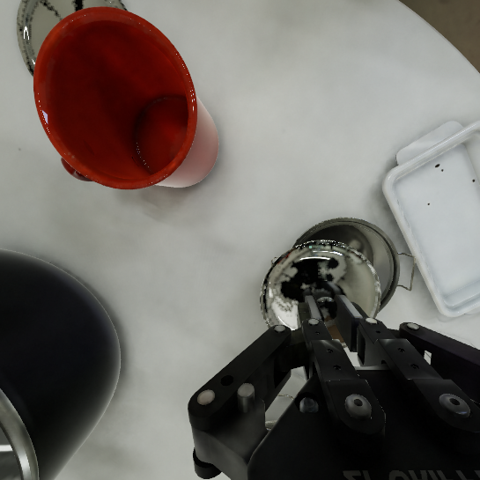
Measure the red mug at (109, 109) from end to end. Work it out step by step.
True size ≈ 9.1 cm
Endpoints: (49, 139), (188, 71)
Size in pixels = √((188 - 49)² + (139 - 71)²) = 155 px
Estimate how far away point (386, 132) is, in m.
0.202
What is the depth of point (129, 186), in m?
0.135
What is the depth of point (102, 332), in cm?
21.8
